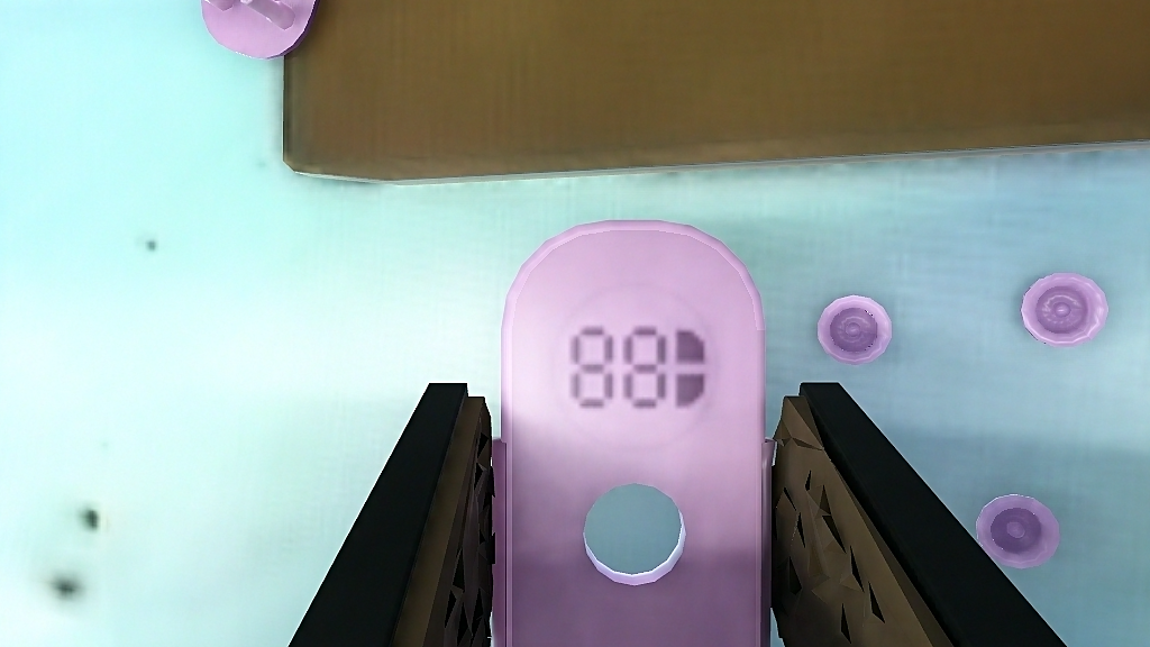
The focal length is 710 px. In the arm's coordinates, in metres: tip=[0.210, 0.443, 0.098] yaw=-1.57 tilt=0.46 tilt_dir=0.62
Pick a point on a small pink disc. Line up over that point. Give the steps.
Small pink disc: pixel (850, 317)
Going straight down, the gripper lands at: (688, 416)
Error right in the picture ≈ 0.027 m
Error up in the picture ≈ 0.019 m
Picture right, in the arm's axes = (cos(yaw), sin(yaw)) = (cos(-1.57), sin(-1.57)) = (0.001, -1.000)
Picture up, in the arm's axes = (-sin(yaw), cos(yaw)) = (1.000, 0.001)
Move = error right × picture right + error up × picture up = 0.027 × (0.001, -1.000) + 0.019 × (1.000, 0.001) = (0.019, -0.027) m
Target = tip + move = (0.210, 0.443) + (0.019, -0.027) = (0.229, 0.416) m
Length of the move = √(0.019² + (-0.027)²) = 0.033 m
Lined up already (within 0.02 m)? 0.033 ≥ 0.02, so no
